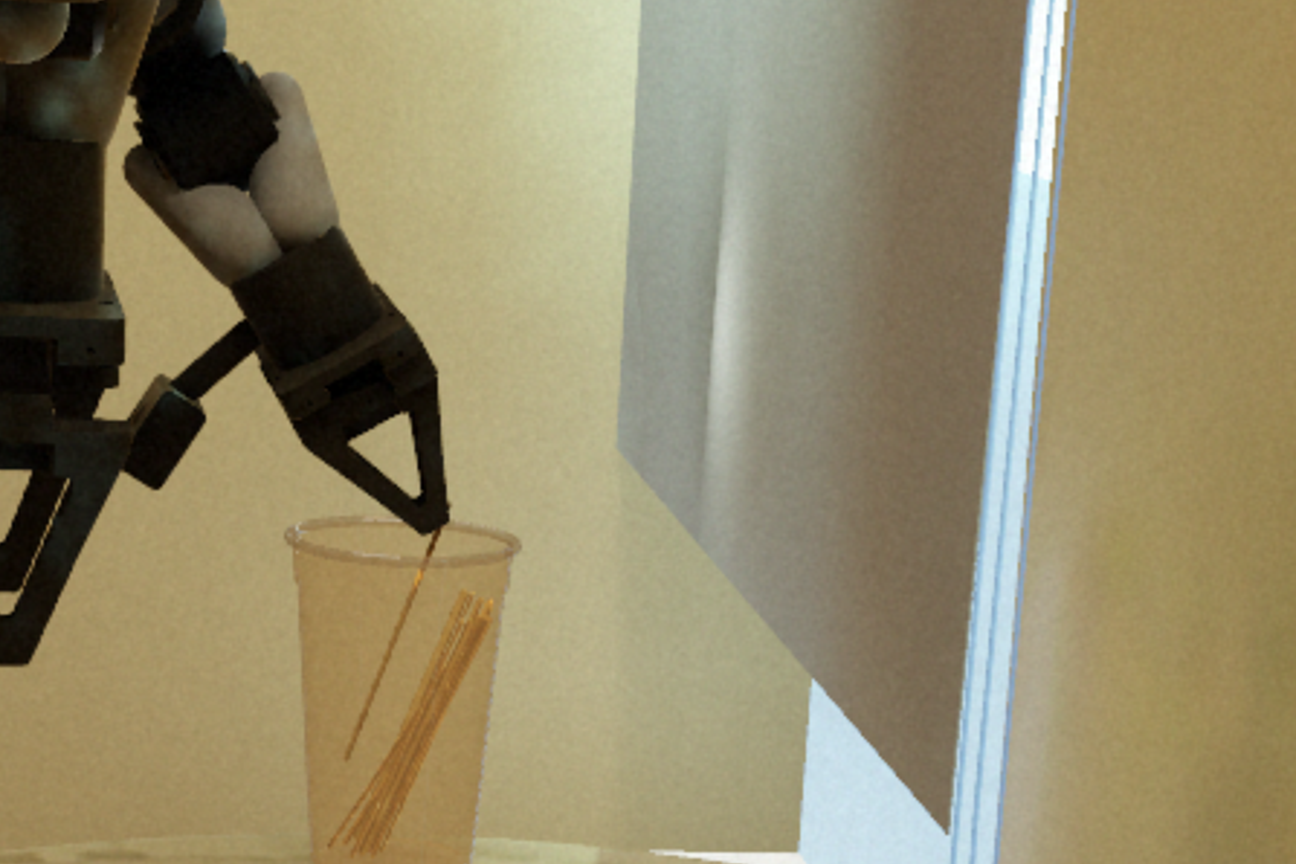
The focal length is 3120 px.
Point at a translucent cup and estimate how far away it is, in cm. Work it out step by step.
Pixel: (398, 616)
Endpoints: (301, 701), (492, 701)
Size in pixels = 492 - 301 = 191 px
True size: about 8.8 cm
Distance from the camera = focal length * true size / size in pixels = 3120 * 8.8 / 191 = 143.7 cm
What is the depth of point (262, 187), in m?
1.362
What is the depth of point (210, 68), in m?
1.362
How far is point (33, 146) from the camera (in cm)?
87.3
